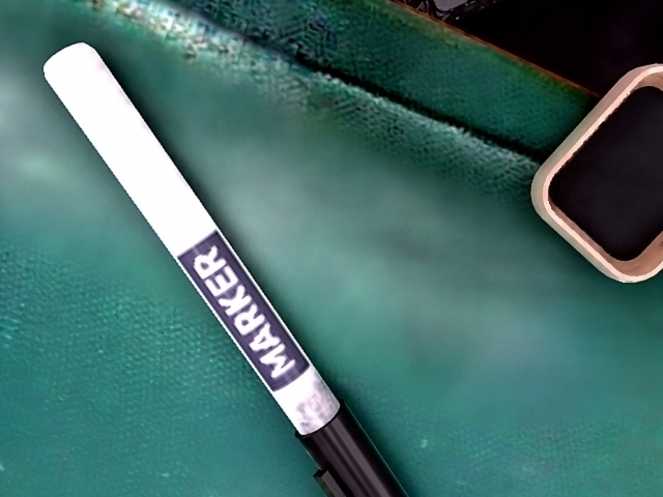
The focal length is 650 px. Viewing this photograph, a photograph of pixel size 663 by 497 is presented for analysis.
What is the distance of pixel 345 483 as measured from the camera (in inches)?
6.23

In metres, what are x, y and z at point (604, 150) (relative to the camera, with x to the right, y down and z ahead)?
(0.065, -0.023, 0.156)

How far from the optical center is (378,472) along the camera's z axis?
0.16 meters

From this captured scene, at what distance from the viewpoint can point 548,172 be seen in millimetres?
152

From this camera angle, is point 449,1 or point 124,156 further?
point 449,1

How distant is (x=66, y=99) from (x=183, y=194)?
3.3 centimetres

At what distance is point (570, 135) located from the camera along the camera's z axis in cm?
15.5

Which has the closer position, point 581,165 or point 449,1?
point 581,165

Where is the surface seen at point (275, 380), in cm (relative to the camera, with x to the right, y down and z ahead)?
(-1.3, 3.1, 15.5)

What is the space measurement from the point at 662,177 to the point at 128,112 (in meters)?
0.13

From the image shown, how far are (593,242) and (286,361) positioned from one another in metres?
0.08

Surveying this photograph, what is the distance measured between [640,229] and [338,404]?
3.37 inches

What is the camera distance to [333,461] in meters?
0.16

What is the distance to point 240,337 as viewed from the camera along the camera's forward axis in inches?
6.04

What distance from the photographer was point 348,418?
0.16m

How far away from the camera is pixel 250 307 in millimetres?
153

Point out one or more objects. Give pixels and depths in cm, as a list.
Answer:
- black pen cap [340, 441]: 15.6 cm
